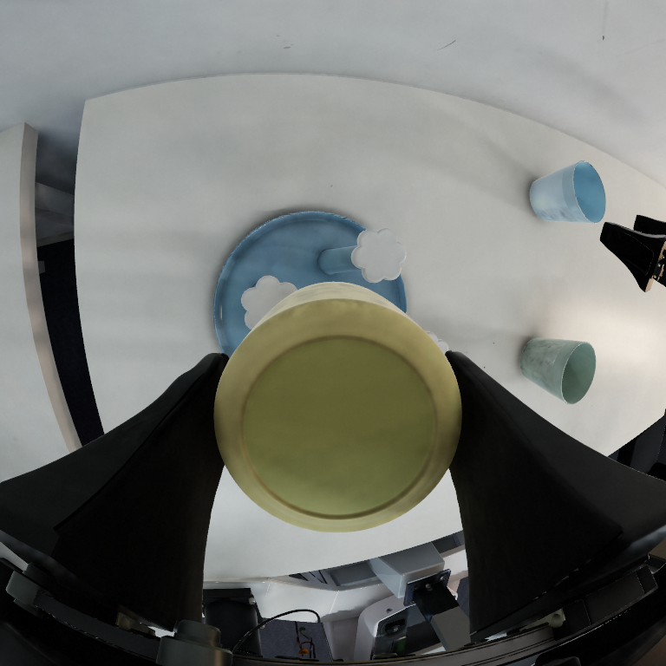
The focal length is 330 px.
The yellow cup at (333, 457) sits 6.8cm from the camera.
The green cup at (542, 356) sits 33.9cm from the camera.
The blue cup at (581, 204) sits 32.1cm from the camera.
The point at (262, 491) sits 6.8cm from the camera.
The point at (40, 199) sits 31.5cm from the camera.
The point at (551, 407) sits 41.9cm from the camera.
